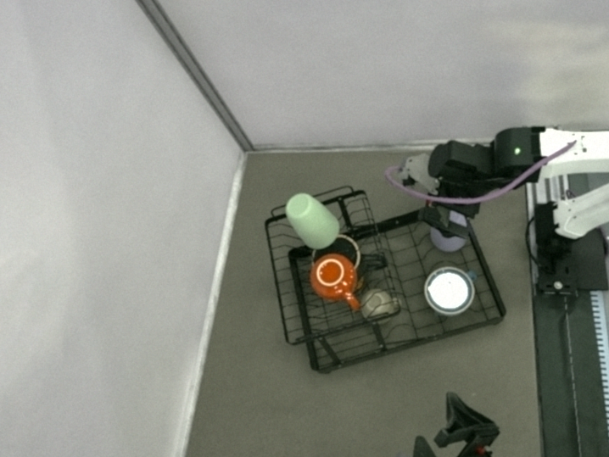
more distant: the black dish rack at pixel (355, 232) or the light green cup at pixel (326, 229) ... The black dish rack.
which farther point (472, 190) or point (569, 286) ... Point (569, 286).
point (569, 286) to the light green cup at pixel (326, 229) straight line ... 513mm.
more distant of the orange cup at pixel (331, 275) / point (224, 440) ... Point (224, 440).
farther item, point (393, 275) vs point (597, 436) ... Point (393, 275).
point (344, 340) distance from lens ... 1117mm.
